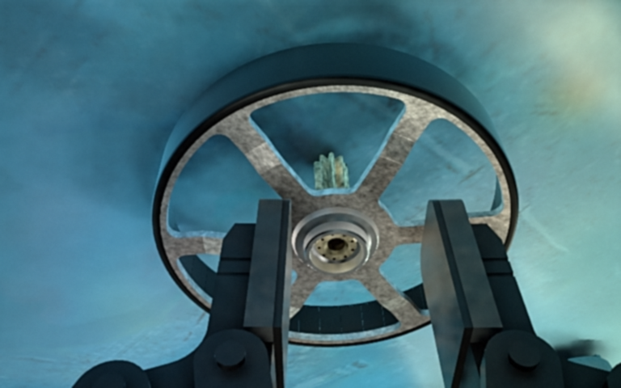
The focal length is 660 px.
- From the camera, how far is point x=580, y=288 (centimeters)? Tell me briefly.
- Around 30.3 centimetres.
- How far away from the viewer does point x=503, y=292 sit (centimeters)? Tell me briefly.
- It's roughly 12.5 centimetres from the lens.
- Tell me the distance from the camera to point x=124, y=64. I need it in centimeters. Tell me briefly.
- Approximately 13.8 centimetres.
- How far from the camera would you say point x=580, y=385 is (centimeters)? Tell me briefly.
- Somewhere near 10.9 centimetres.
